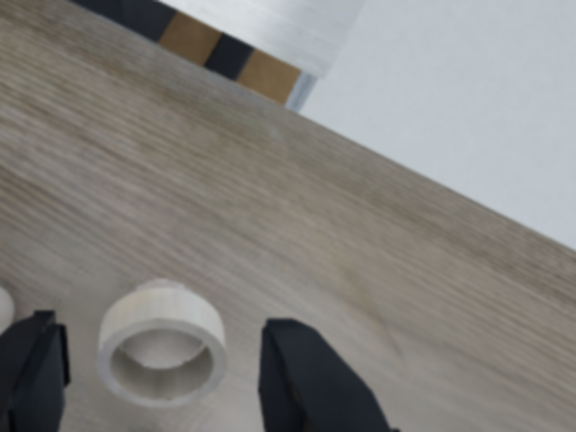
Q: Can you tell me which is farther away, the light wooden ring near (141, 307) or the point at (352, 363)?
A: the point at (352, 363)
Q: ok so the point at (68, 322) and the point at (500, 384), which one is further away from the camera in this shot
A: the point at (500, 384)
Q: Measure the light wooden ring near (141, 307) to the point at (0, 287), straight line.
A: around 13.3 centimetres
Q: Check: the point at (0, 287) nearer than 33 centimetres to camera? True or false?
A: true
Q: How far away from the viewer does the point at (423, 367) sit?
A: around 27.0 centimetres
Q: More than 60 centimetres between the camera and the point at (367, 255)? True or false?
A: false
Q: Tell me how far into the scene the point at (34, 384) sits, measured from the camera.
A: around 9.0 centimetres
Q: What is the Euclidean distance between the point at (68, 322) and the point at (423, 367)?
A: around 18.1 centimetres
